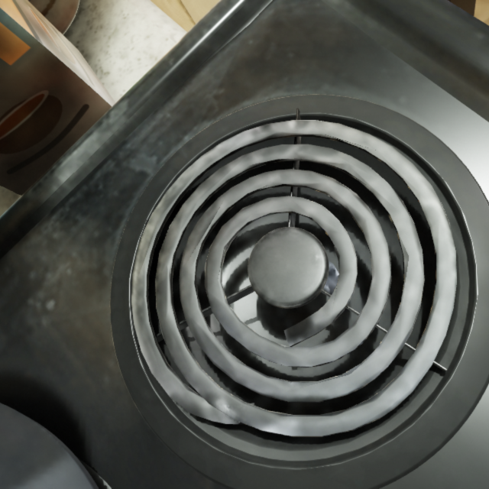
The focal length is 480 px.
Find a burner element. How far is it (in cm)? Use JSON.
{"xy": [276, 257], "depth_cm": 22.0}
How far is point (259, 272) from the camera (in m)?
0.221
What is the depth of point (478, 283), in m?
0.201
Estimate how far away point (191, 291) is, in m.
0.223
